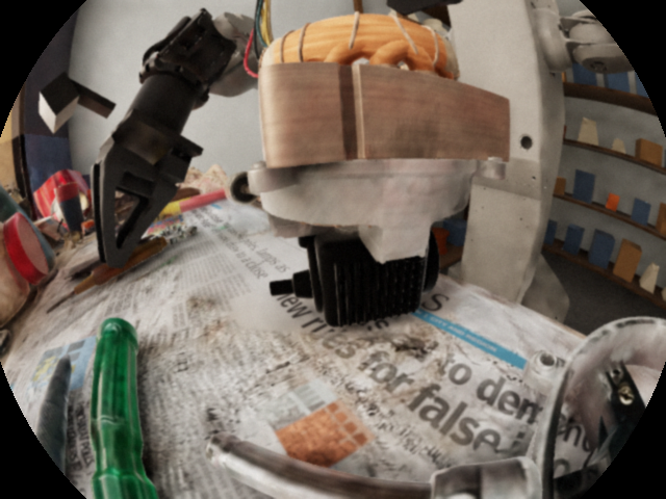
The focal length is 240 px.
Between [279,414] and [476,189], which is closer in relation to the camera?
[279,414]

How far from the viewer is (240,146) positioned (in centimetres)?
89.5

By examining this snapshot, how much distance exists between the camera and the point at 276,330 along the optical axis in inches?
3.59

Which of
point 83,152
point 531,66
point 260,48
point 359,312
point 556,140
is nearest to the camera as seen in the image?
point 359,312

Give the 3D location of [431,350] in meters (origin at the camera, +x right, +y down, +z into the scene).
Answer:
(0.034, 0.036, 0.075)

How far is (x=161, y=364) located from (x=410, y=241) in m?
0.099

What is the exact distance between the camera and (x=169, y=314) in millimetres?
100

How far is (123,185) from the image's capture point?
4.81 inches

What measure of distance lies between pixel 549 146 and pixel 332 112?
547 millimetres

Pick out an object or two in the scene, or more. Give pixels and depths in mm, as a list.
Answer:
- green handled screwdriver [117,349]: 57 mm
- wound stator [447,124]: 49 mm
- amber screwdriver [99,273]: 119 mm

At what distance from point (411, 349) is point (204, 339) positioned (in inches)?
3.19

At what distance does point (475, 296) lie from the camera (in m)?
0.099

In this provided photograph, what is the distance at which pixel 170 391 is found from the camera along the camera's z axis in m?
0.060

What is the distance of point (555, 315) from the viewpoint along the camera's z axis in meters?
0.485

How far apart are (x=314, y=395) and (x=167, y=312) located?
0.089 metres

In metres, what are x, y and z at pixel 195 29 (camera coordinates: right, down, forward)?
(-0.123, -0.196, 0.126)

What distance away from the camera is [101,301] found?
0.106m

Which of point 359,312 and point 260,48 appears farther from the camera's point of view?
point 260,48
